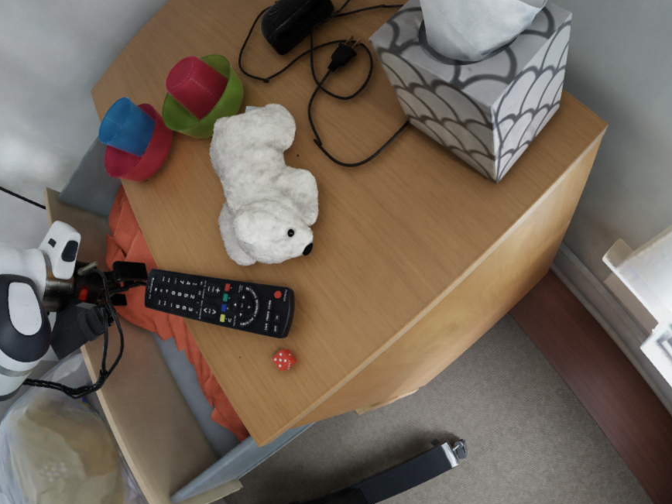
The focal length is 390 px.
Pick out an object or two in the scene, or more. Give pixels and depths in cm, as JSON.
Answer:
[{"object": "black cable", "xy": [341, 54], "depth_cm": 41.9}, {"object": "patterned tissue box", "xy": [495, 77], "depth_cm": 22.0}, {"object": "white plush toy", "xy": [255, 200], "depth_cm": 35.8}, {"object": "black remote control", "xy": [252, 315], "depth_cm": 37.7}]

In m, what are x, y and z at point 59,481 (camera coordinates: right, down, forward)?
(-0.701, 0.575, 0.702)

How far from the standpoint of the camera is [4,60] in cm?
57.0

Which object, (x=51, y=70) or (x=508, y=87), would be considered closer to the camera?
(x=508, y=87)

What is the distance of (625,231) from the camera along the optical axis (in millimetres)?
500

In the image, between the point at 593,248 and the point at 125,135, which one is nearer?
the point at 125,135

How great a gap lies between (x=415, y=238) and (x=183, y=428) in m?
0.572

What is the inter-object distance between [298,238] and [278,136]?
0.109 meters

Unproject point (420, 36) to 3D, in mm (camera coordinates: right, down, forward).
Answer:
(63, -164, 263)

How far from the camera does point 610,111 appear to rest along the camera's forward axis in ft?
1.124

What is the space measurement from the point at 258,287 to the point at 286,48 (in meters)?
0.312

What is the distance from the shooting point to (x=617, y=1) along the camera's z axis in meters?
0.217

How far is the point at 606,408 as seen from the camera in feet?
2.657

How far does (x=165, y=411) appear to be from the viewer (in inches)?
25.29

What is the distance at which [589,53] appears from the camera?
303mm

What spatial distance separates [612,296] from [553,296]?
0.669 ft

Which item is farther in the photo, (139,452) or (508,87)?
(139,452)

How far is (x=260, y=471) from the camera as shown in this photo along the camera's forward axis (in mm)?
1136
